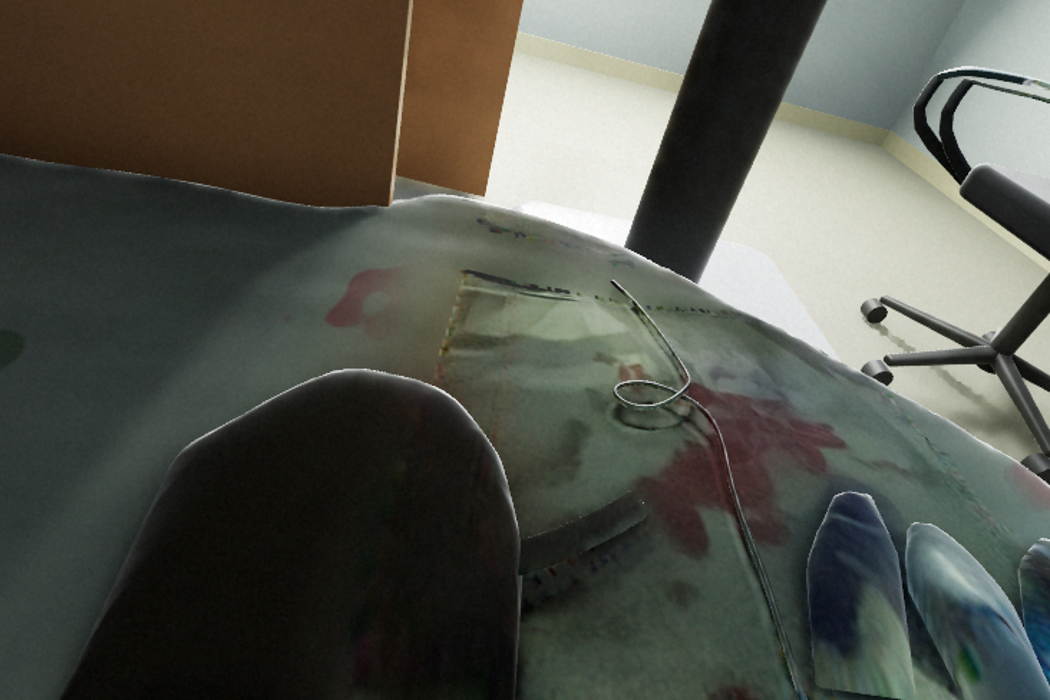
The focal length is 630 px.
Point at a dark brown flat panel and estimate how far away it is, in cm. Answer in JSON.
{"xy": [313, 636], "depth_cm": 24.3}
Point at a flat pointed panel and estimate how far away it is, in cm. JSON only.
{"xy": [836, 578], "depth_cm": 34.1}
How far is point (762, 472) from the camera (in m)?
0.42
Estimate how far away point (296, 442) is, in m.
0.30
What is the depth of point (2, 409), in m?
0.32
